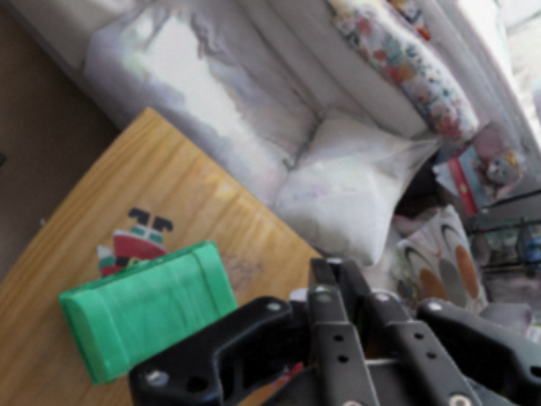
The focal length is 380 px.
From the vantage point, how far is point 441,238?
3.964 ft

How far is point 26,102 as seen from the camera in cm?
111.9

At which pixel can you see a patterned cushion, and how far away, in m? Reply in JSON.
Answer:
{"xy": [436, 256], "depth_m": 1.199}

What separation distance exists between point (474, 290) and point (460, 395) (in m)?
1.403

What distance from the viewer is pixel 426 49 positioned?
46.09 inches

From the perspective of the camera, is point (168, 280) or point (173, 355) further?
point (168, 280)

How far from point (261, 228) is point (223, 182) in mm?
68

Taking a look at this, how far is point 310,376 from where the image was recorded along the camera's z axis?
8.6 cm

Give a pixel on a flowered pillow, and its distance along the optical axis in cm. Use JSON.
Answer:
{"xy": [407, 53], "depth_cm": 116.1}

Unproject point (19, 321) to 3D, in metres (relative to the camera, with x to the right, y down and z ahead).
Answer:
(-0.224, 0.102, 0.271)

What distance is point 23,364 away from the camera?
0.263 m

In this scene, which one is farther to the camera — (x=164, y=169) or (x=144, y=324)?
(x=164, y=169)

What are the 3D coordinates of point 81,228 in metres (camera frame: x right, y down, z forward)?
(-0.177, 0.021, 0.322)

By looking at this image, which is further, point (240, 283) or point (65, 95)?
point (65, 95)

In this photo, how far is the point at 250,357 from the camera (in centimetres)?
12.3

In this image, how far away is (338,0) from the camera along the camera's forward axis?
1149mm

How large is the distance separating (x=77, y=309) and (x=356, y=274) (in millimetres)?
189

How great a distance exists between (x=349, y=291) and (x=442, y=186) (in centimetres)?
142.3

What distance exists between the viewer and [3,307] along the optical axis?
10.45 inches
